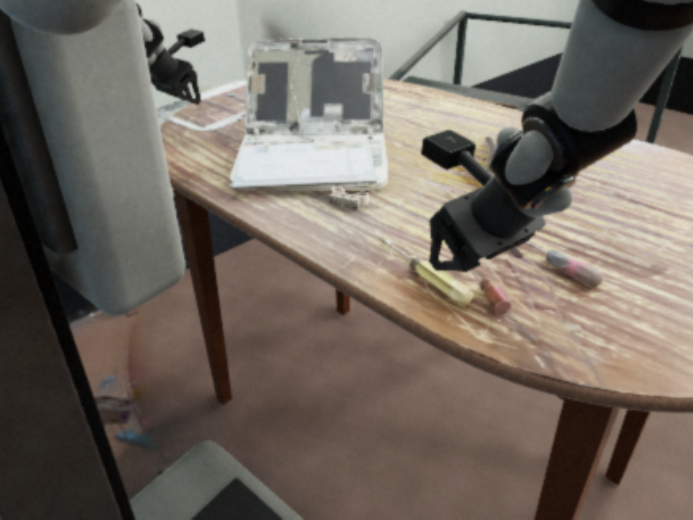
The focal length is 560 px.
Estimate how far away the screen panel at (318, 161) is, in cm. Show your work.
Real size ≈ 23.1 cm
Endpoints: (237, 165), (371, 160)
Size in the image = √((371 − 237)² + (165 − 160)²) = 134 px
Distance = focal length × real size ÷ size in the image = 560 × 23.1 ÷ 134 = 96.5 cm
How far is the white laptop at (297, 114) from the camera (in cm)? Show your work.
Real size ≈ 26.3 cm
Endpoints: (245, 114), (382, 114)
Size in the image = 382 − 245 = 137 px
Distance = focal length × real size ÷ size in the image = 560 × 26.3 ÷ 137 = 107.5 cm
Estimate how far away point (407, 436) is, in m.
1.36
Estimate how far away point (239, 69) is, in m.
1.81
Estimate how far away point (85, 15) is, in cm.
30.5
